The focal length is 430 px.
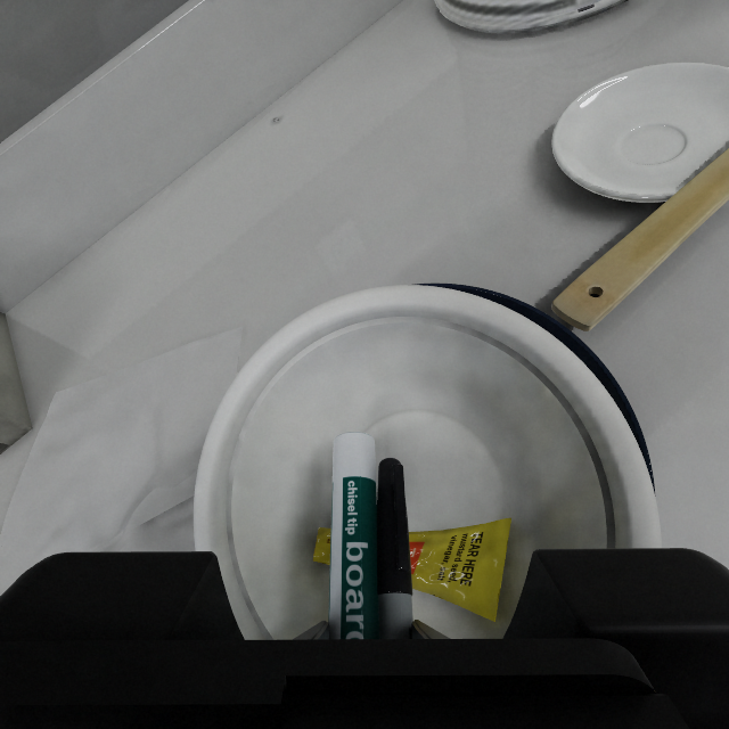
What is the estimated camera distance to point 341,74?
44.3 cm

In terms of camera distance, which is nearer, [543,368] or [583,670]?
[583,670]

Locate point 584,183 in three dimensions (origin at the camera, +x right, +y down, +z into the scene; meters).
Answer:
(0.137, -0.112, 0.265)

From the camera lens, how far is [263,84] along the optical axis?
0.443 meters

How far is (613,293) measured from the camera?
222mm

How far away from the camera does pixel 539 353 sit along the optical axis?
13.3 cm

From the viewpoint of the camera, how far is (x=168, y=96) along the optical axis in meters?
0.401

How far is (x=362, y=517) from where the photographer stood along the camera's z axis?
153 mm

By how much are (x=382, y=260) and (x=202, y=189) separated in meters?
0.231

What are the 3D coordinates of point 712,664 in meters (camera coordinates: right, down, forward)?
(0.031, 0.027, 0.038)

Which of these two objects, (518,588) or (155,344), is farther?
(155,344)

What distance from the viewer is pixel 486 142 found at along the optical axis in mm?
335

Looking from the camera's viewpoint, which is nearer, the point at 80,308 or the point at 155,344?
the point at 155,344

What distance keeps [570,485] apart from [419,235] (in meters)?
0.216

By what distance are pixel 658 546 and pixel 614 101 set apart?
1.020 feet

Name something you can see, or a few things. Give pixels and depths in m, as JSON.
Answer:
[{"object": "green marker", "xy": [353, 614], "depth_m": 0.134}, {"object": "yellow packet", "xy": [459, 553], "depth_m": 0.174}, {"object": "wooden spoon", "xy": [644, 247], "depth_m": 0.228}]

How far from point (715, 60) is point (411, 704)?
43.6cm

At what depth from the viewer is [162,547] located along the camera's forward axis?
0.856 ft
